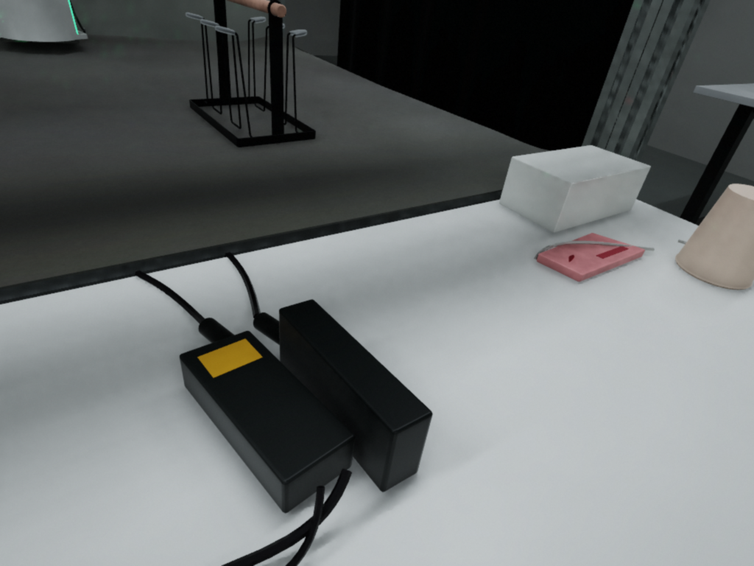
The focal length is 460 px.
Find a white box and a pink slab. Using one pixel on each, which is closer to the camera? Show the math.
White box: pixel (536, 192), depth ≈ 55.6 cm
Pink slab: pixel (576, 257), depth ≈ 48.4 cm
Compare the depths: 48.4 < 55.6
Closer: pink slab
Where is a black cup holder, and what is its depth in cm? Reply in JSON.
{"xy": [275, 4], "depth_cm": 58.7}
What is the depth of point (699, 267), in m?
0.491
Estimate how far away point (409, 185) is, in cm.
60.9
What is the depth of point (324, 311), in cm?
29.5
